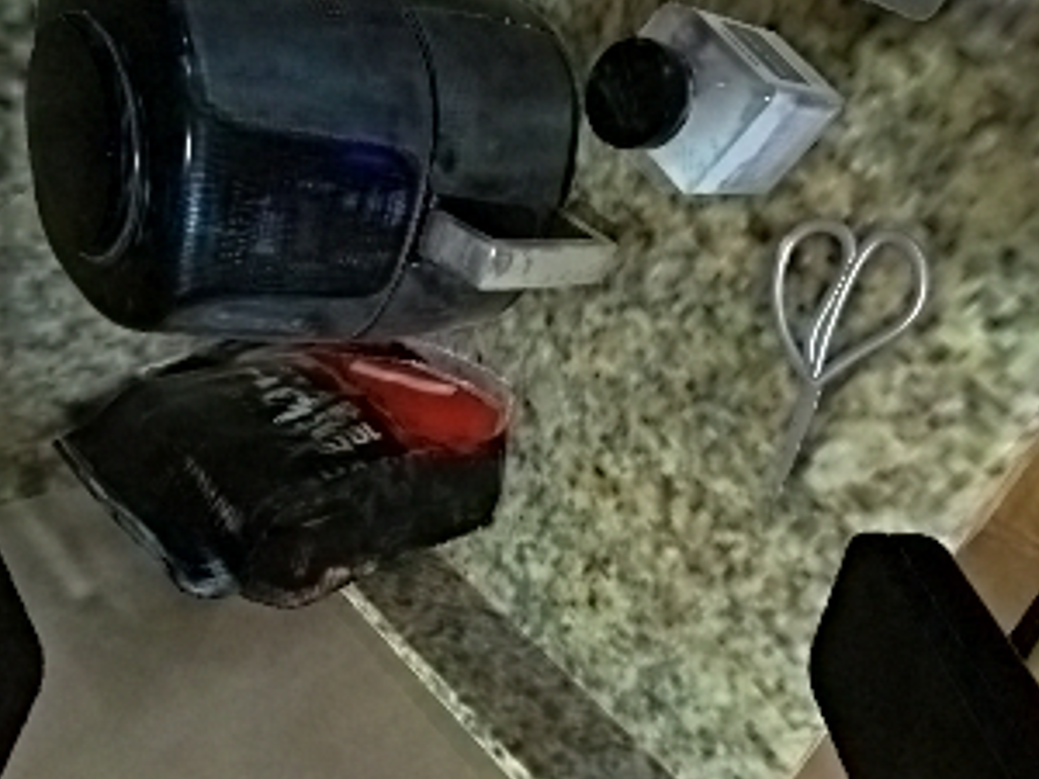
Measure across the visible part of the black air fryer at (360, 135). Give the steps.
Actual size ≈ 36.5 cm
Opposite edges: (27, 135), (580, 135)
Apparent size = 580 − 27 = 553 px
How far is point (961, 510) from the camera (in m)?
0.496
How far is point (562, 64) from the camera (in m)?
0.598
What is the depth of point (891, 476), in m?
0.518
